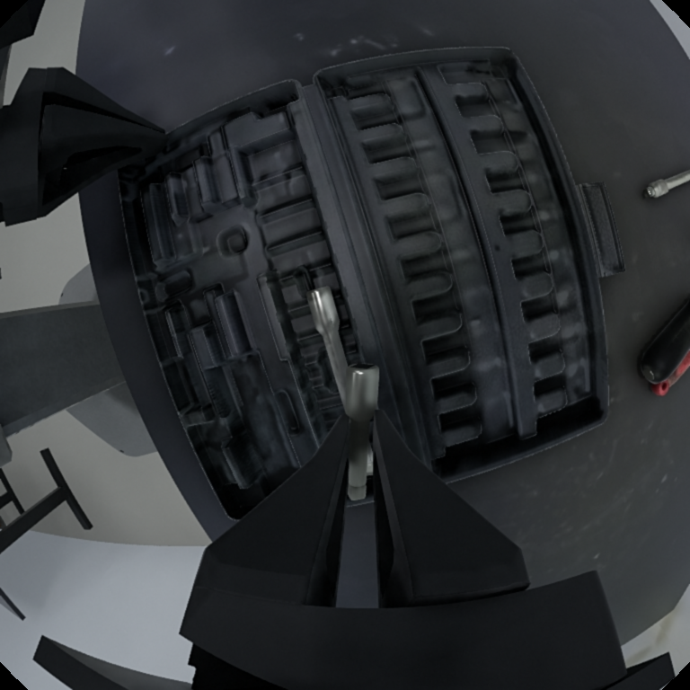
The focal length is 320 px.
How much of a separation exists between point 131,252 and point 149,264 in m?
0.01

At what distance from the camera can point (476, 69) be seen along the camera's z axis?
125 millimetres

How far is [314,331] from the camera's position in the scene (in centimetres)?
15.3

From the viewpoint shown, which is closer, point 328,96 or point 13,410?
point 328,96

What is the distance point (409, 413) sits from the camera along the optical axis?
0.15 meters

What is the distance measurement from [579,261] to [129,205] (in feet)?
0.82

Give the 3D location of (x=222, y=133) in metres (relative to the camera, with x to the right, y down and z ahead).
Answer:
(-0.064, -0.110, 0.135)

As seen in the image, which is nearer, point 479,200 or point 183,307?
point 479,200

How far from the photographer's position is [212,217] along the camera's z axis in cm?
14.7

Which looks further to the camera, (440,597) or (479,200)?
(479,200)

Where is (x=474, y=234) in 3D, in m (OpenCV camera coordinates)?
(0.064, -0.054, 0.143)

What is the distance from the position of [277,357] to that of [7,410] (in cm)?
29.0

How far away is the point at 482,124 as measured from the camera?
12.8cm

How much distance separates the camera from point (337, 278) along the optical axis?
5.83 inches

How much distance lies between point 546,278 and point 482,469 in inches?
4.14

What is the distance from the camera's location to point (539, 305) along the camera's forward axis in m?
0.15

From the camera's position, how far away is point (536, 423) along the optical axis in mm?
161
